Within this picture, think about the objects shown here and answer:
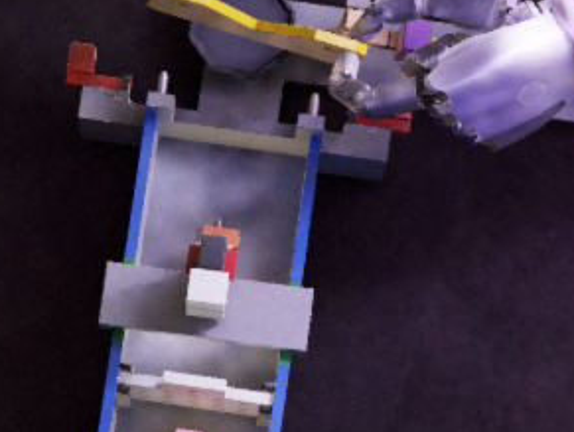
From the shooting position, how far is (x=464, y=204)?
104.44 inches

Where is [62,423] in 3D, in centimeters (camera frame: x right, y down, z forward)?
(-16.4, 15.1, 261.9)

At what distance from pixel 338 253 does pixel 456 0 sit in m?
0.31

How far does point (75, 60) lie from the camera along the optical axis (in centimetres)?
257.6

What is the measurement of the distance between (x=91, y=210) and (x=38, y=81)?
104 mm

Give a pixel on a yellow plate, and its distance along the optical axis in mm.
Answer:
(204, 10), 2452 mm

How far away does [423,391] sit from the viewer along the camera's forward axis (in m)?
2.63

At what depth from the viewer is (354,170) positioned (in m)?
2.62

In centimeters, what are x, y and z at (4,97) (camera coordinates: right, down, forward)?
(-20.9, -8.8, 265.6)

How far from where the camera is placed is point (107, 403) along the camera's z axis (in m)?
2.50

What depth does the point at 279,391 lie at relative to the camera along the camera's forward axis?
8.234 feet

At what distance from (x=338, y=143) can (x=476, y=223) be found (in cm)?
14.3

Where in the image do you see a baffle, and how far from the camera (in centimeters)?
(176, 385), 247.5 centimeters

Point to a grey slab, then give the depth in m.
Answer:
[176,306], 2.505 m

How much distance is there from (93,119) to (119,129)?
0.03 m

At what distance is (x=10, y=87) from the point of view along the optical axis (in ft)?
8.72

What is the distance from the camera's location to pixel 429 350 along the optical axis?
2.63 meters
